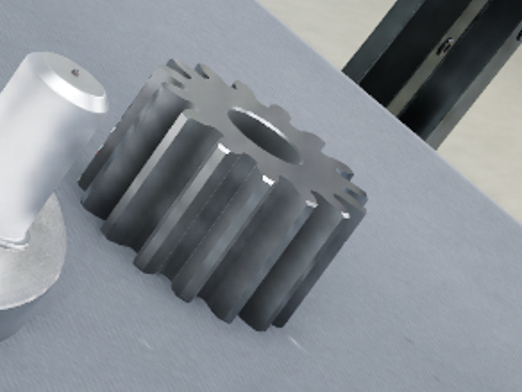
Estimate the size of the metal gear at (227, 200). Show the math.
Actual size ≈ 4.2 cm
Opposite edges: (117, 123), (324, 268)
Apparent size = √((324 − 117)² + (268 − 123)²) = 253 px
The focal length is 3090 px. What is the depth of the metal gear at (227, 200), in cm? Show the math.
Depth = focal length × actual size ÷ apparent size = 3090 × 4.2 ÷ 253 = 51.3 cm
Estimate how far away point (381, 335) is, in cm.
54.7
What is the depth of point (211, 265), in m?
0.50
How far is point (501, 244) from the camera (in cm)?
64.5
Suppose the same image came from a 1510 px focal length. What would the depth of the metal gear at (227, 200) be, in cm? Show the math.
Depth = focal length × actual size ÷ apparent size = 1510 × 4.2 ÷ 253 = 25.1 cm
